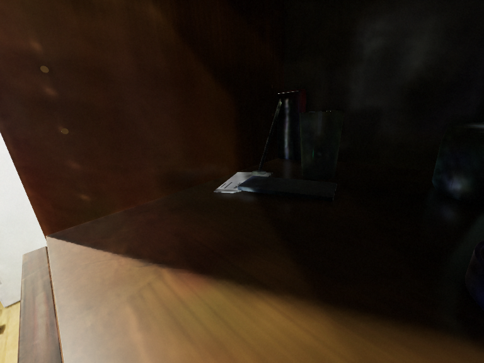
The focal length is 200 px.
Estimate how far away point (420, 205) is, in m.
0.18
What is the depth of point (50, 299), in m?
0.13
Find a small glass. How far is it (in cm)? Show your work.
Location: (317, 140)
Opposite edges: (322, 110), (322, 179)
Span in pixels = 179 - 110 = 69 px
True span ≈ 8.5 cm
Depth = focal length × true span / span in pixels = 200 × 8.5 / 69 = 24.6 cm
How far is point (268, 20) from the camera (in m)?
0.33
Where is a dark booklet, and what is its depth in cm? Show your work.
Location: (290, 188)
Opposite edges: (244, 181), (335, 192)
Span in pixels = √((335 - 244)² + (192 - 181)²) = 92 px
True span ≈ 10.5 cm
Depth = focal length × true span / span in pixels = 200 × 10.5 / 92 = 22.8 cm
